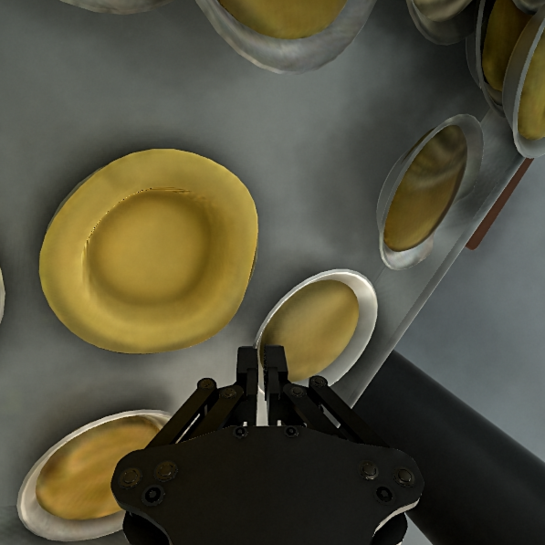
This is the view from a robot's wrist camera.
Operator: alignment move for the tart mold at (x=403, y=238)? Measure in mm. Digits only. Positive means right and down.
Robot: [70, -42]
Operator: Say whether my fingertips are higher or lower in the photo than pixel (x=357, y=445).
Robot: higher
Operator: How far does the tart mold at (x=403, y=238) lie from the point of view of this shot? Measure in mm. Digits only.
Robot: 184
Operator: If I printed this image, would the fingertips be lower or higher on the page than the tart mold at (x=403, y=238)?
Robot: lower
